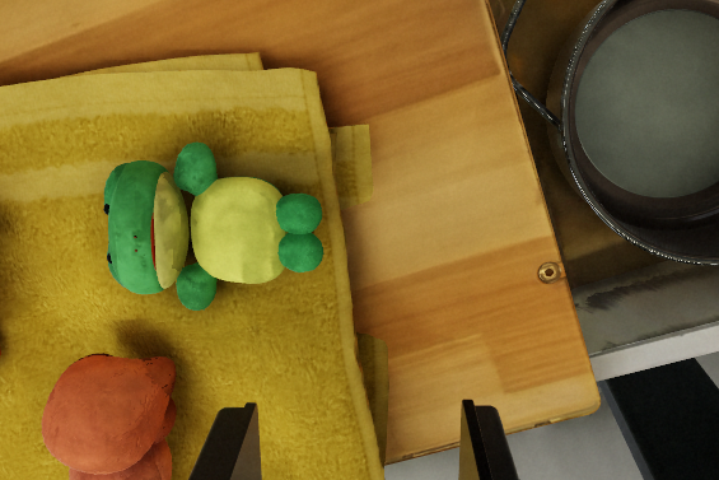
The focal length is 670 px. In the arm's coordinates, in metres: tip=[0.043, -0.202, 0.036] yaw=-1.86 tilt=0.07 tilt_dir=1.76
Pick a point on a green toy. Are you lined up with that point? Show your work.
Green toy: at (247, 247)
Spot straight below the gripper: (386, 246)
Error right in the image ≈ -0.042 m
Error up in the image ≈ 0.012 m
Image right, in the arm's axes = (cos(yaw), sin(yaw)) = (cos(-1.86), sin(-1.86)) = (-0.285, -0.958)
Image up, in the arm's axes = (-sin(yaw), cos(yaw)) = (0.958, -0.285)
Move = error right * image right + error up * image up = -0.042 * (-0.285, -0.958) + 0.012 * (0.958, -0.285) = (0.023, 0.037) m
Goal = tip + move = (0.043, -0.202) + (0.023, 0.037) = (0.066, -0.165) m
Distance to move = sqrt(0.023^2 + 0.037^2) = 0.044 m
Lined up (within 0.02 m)? 0.044 >= 0.02, so no
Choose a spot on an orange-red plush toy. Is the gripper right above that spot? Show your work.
Orange-red plush toy: at (112, 411)
Spot straight below the gripper: (386, 246)
Error right in the image ≈ -0.085 m
Error up in the image ≈ -0.038 m
Image right, in the arm's axes = (cos(yaw), sin(yaw)) = (cos(-1.86), sin(-1.86)) = (-0.285, -0.958)
Image up, in the arm's axes = (-sin(yaw), cos(yaw)) = (0.958, -0.285)
Move = error right * image right + error up * image up = -0.085 * (-0.285, -0.958) + (-0.038) * (0.958, -0.285) = (-0.012, 0.092) m
Goal = tip + move = (0.043, -0.202) + (-0.012, 0.092) = (0.031, -0.110) m
Distance to move = sqrt((-0.012)^2 + 0.092^2) = 0.093 m
Lined up (within 0.02 m)? 0.093 >= 0.02, so no
